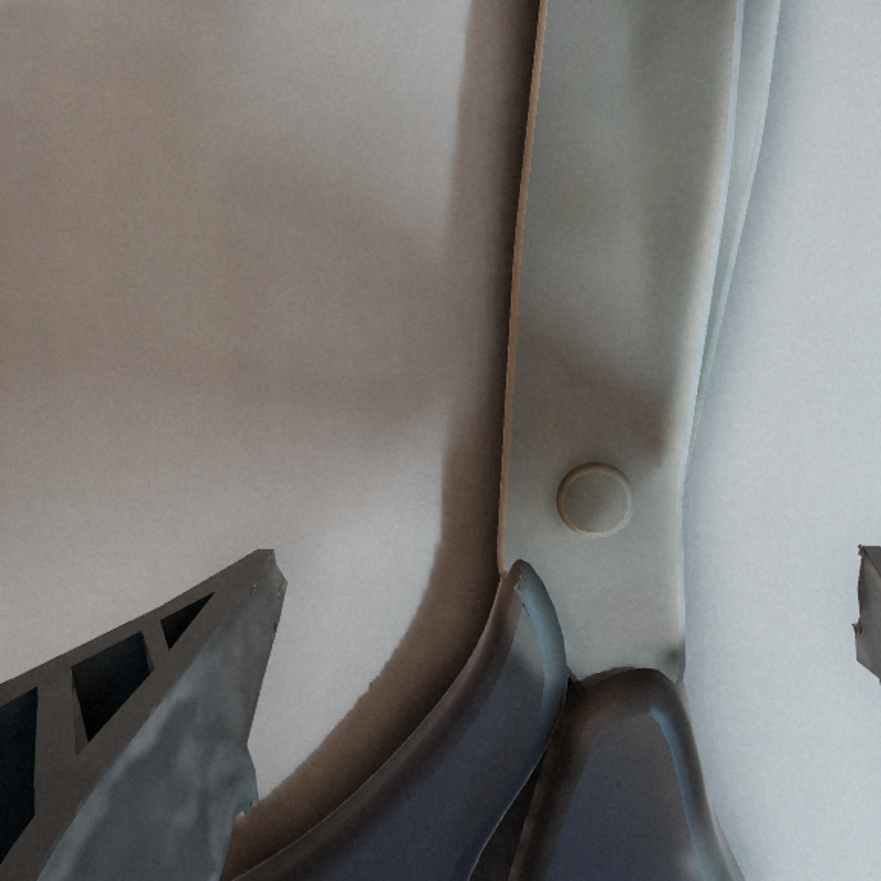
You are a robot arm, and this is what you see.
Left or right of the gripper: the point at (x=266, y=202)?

left

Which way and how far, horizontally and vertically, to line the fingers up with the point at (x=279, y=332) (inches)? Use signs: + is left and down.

[1.2, -0.6]

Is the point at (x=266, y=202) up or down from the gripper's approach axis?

up

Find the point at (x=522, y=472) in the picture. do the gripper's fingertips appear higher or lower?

lower

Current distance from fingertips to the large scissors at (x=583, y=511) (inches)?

0.7

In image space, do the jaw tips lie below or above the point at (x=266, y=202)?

below

